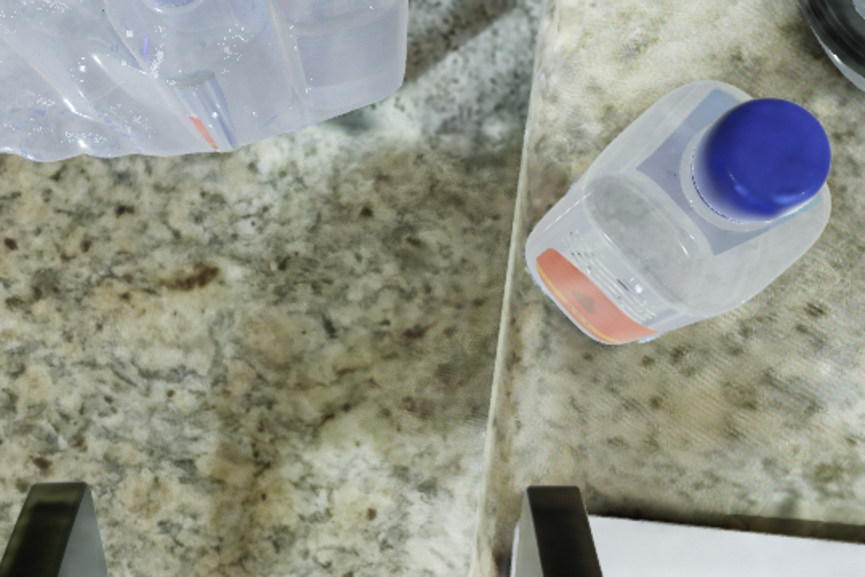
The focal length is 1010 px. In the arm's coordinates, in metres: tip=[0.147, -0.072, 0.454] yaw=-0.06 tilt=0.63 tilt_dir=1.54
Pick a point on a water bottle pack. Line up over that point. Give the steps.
Water bottle pack: pixel (223, 121)
Spot straight below the gripper: (359, 425)
Error right in the image: about -0.066 m
Error up in the image: about 0.150 m
Image right, in the arm's axes = (cos(yaw), sin(yaw)) = (cos(-0.06), sin(-0.06)) = (0.998, -0.060)
Image up, in the arm's axes = (-sin(yaw), cos(yaw)) = (0.060, 0.998)
Move = error right * image right + error up * image up = -0.066 * (0.998, -0.060) + 0.150 * (0.060, 0.998) = (-0.057, 0.154) m
Target = tip + move = (0.147, -0.072) + (-0.057, 0.154) = (0.090, 0.082) m
Distance to move = sqrt((-0.057)^2 + 0.154^2) = 0.164 m
Lined up already (within 0.02 m)? 0.164 >= 0.02, so no
